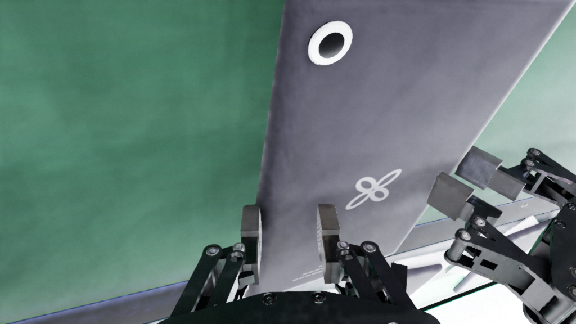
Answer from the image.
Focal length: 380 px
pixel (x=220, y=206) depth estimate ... 25.2 cm
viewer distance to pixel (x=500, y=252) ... 16.0 cm
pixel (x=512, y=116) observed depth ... 31.8 cm
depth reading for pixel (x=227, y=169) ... 22.7 cm
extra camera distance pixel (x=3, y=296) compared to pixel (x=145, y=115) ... 5.6 cm
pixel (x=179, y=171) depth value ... 21.3 cm
